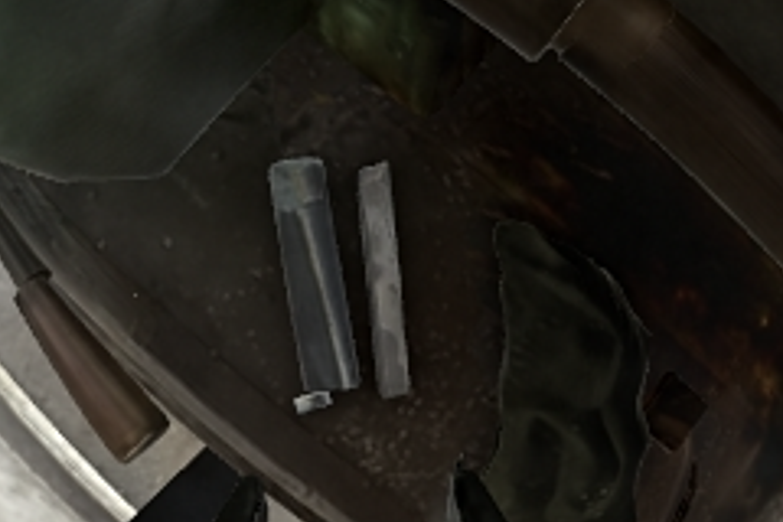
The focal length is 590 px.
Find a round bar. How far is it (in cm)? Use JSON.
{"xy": [311, 203], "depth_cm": 22.5}
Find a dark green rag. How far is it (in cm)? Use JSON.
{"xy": [559, 318], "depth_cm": 21.6}
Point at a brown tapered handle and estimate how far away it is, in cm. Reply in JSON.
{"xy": [96, 393], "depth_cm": 11.9}
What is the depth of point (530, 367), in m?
0.213
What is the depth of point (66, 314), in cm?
12.6
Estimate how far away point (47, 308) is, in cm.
12.4
